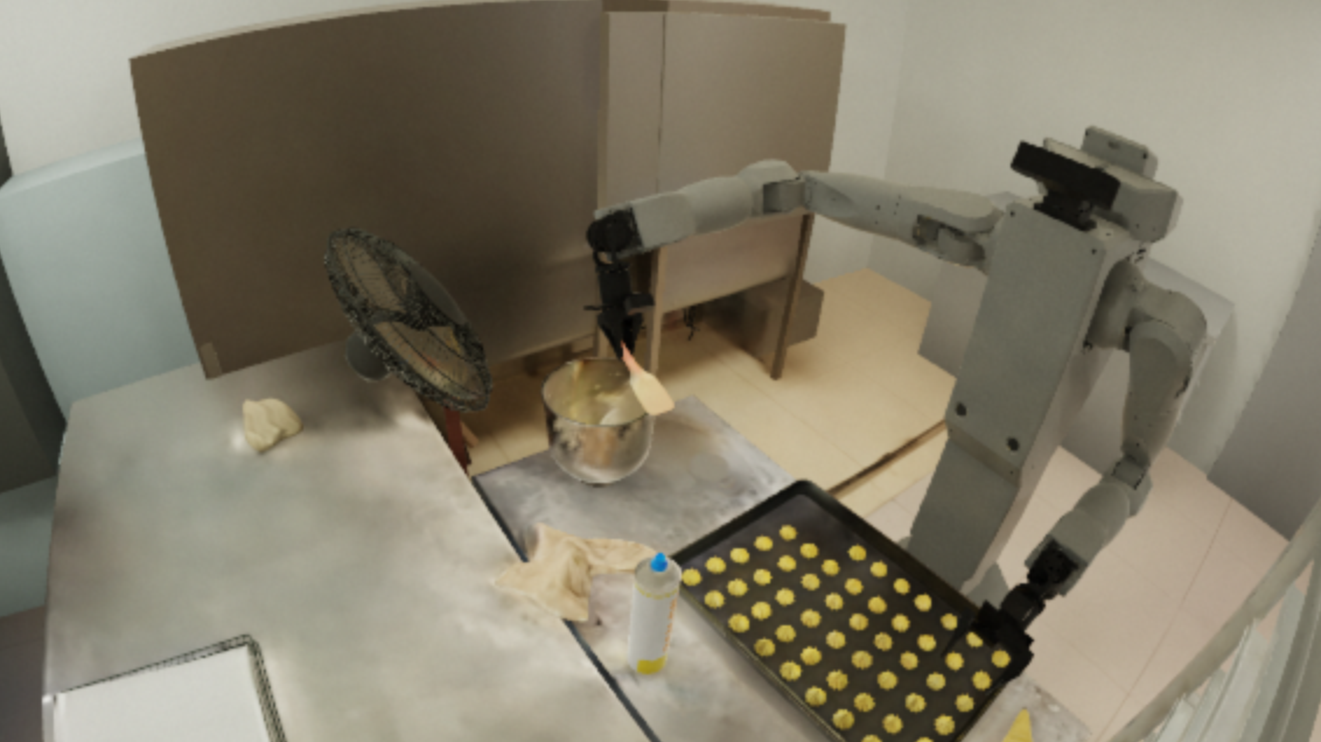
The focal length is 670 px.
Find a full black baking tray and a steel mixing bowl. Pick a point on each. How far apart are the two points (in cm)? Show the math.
Full black baking tray: at (808, 523), depth ≈ 125.8 cm
Steel mixing bowl: at (577, 414), depth ≈ 144.0 cm
Gap across the image ≈ 50.8 cm
Depth gap = 144.0 - 125.8 = 18.2 cm
Straight-line distance = √(gap across the image² + depth gap²) = √(50.8² + 18.2²) = 54.0 cm
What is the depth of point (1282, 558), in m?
0.432
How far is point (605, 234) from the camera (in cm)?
111.2
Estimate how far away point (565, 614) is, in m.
1.078
